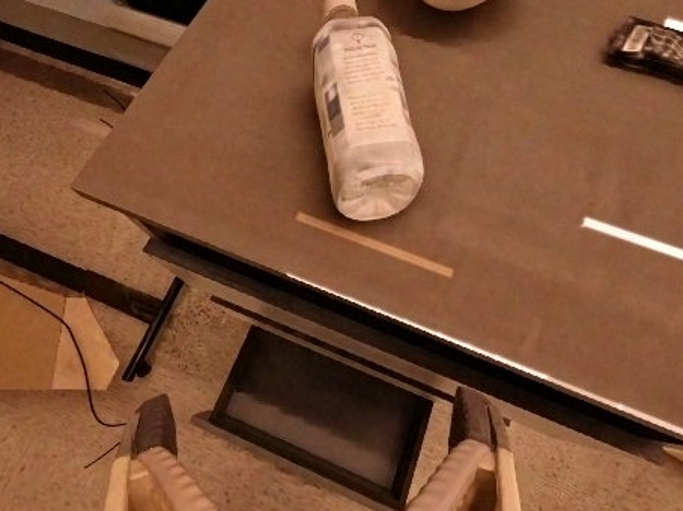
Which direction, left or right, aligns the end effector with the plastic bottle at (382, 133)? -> right
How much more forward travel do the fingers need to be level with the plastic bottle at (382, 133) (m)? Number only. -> 0.073
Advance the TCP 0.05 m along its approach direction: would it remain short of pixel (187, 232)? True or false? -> True
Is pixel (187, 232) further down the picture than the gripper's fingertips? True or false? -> False
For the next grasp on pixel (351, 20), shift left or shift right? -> right
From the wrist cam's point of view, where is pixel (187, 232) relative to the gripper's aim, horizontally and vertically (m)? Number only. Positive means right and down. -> -0.101, -0.071
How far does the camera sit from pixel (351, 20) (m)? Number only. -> 0.228
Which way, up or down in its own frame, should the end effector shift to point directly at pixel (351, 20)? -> up
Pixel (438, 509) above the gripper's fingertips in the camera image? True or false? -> False
